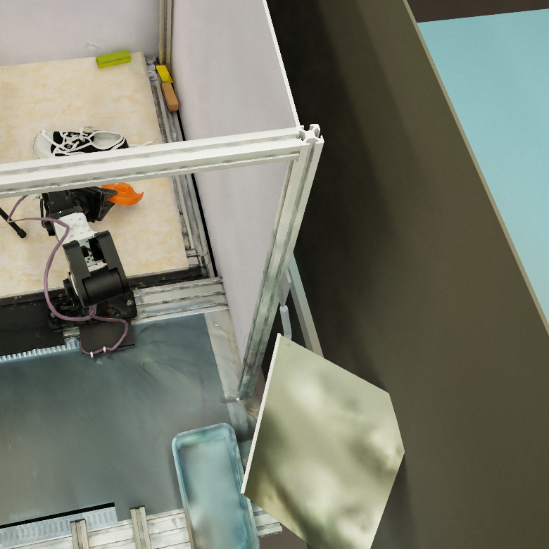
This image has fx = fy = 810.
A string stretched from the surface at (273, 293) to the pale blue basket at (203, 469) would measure 0.5 m.
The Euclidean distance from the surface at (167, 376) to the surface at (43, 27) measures 1.0 m.
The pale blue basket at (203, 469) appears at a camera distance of 1.7 m.
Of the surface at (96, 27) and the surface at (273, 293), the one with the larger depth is the surface at (96, 27).
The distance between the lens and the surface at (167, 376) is 1.8 m.
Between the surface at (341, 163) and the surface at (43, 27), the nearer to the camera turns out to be the surface at (341, 163).
